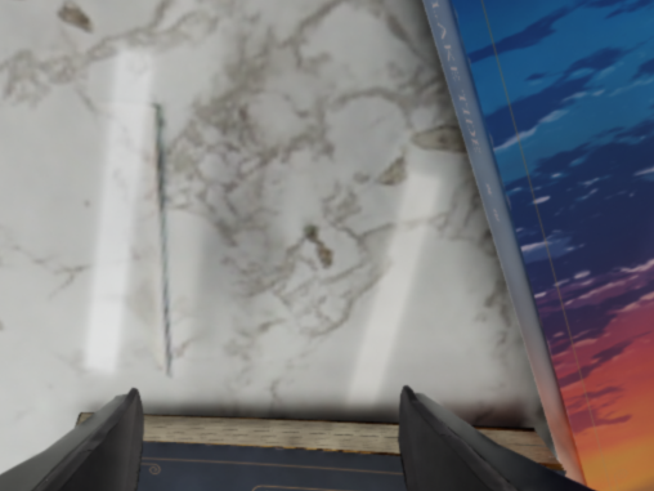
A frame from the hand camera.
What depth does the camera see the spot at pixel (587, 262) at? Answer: 16.2 cm
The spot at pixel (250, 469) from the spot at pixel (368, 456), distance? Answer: 3.6 cm
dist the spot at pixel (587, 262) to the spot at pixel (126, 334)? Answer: 13.0 cm
